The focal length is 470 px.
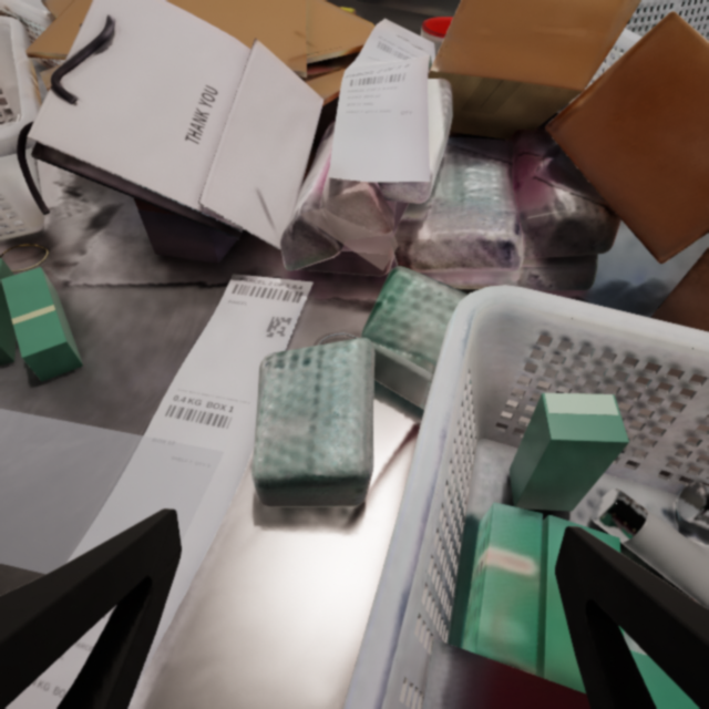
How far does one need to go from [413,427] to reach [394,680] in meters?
0.196

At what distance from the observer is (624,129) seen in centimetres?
35.0

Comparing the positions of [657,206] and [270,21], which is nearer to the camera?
[657,206]

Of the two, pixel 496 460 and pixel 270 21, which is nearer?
pixel 496 460

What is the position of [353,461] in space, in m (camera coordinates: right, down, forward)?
(0.000, 0.061, 0.264)

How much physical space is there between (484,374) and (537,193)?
192mm

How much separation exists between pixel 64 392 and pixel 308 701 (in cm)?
27.4

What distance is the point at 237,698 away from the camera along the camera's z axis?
24.5cm

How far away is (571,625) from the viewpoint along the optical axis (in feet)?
0.325

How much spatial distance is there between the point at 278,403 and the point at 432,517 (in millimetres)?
133

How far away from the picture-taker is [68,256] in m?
0.452

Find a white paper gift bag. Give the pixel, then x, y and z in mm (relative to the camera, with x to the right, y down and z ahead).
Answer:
(183, 88), at (-142, -221, 386)

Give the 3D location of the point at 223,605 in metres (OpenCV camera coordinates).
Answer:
(-0.077, 0.146, 0.271)

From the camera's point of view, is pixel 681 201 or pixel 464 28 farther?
pixel 464 28

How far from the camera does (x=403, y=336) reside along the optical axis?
330mm

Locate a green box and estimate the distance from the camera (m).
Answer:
[556,463], 0.250 m

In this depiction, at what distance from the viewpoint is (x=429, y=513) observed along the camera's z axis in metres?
0.193

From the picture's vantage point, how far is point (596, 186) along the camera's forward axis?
0.373 metres

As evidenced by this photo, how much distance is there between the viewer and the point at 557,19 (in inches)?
15.44
